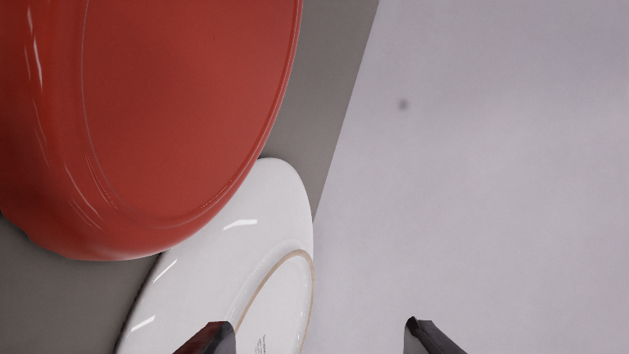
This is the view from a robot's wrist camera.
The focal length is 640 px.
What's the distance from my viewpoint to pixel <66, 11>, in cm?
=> 15.8 centimeters
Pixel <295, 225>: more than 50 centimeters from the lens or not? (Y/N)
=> N
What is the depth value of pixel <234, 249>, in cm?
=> 29.9 centimeters
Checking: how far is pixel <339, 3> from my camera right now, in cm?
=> 39.0 centimeters
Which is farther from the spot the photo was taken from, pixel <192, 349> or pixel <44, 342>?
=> pixel <44, 342>
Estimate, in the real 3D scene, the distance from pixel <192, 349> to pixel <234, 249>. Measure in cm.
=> 18.0 centimeters
